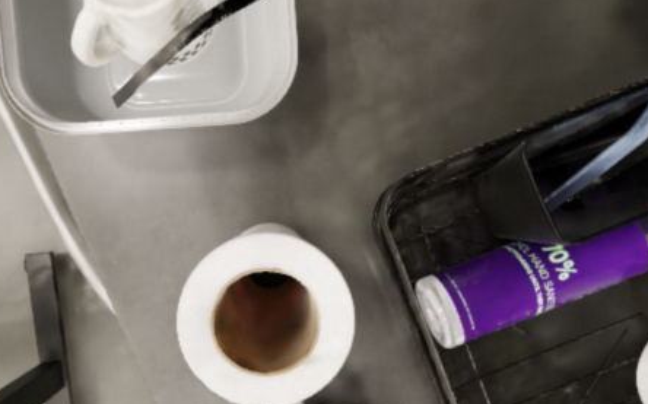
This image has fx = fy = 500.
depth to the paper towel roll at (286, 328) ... 236 millimeters.
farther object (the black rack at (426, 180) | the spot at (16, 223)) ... The spot at (16, 223).
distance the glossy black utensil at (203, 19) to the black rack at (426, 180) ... 173 millimeters.
